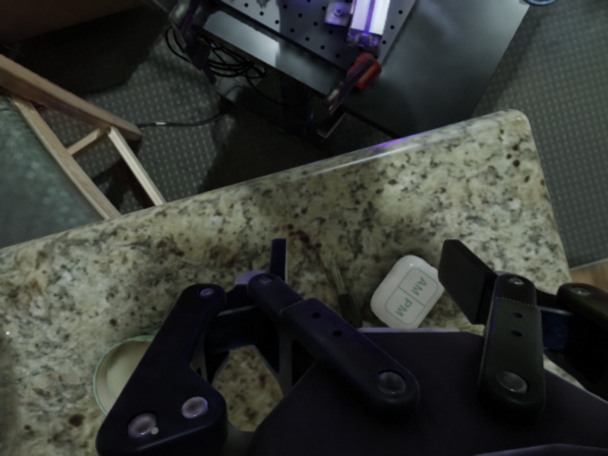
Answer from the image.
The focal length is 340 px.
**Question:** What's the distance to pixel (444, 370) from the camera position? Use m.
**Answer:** 0.082

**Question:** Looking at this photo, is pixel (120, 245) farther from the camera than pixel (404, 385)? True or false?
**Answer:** true

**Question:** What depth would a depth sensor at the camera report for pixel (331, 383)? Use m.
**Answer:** 0.079

